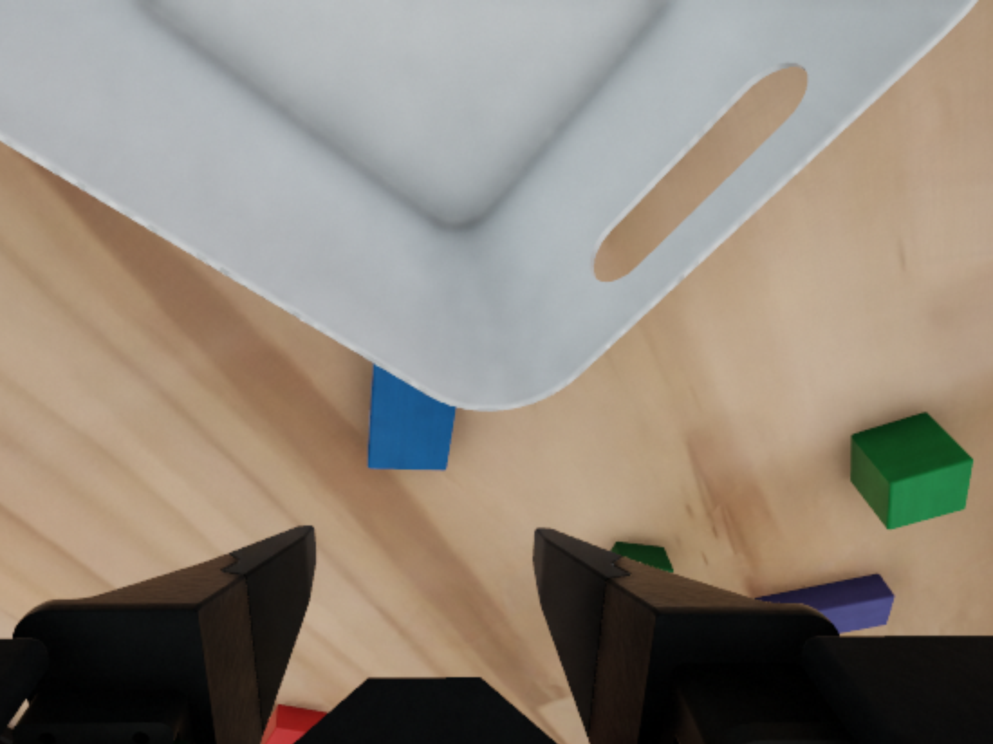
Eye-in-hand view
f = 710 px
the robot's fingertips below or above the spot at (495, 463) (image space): below
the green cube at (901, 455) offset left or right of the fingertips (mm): 187 right
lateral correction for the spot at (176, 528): left
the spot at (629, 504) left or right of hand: right
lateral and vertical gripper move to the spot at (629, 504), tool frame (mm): 91 right, 56 down
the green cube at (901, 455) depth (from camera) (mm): 280
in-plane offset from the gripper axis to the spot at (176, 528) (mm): 106 left, 61 down
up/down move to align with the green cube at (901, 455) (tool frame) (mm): 21 down
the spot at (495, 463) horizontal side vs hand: right
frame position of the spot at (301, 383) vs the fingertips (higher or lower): higher
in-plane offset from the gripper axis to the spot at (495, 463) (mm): 30 right, 30 down
